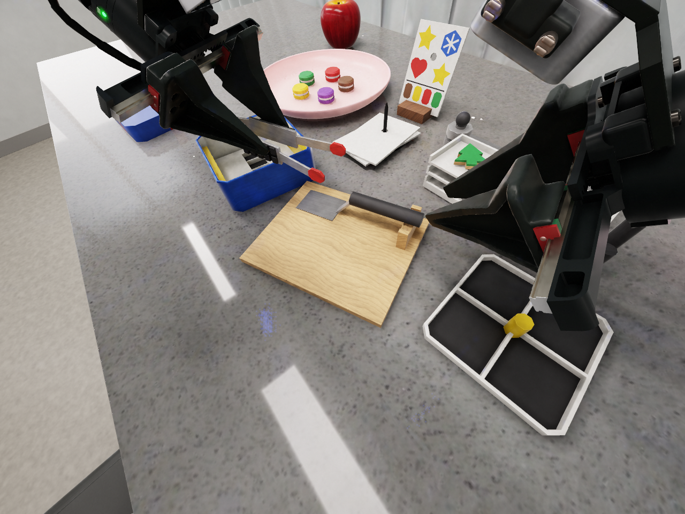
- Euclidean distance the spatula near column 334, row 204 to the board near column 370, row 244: 7.1 cm
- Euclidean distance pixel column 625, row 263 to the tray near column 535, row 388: 16.5 cm
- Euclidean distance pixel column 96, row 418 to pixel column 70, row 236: 105.2 cm
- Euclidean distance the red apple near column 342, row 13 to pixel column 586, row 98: 58.3 cm
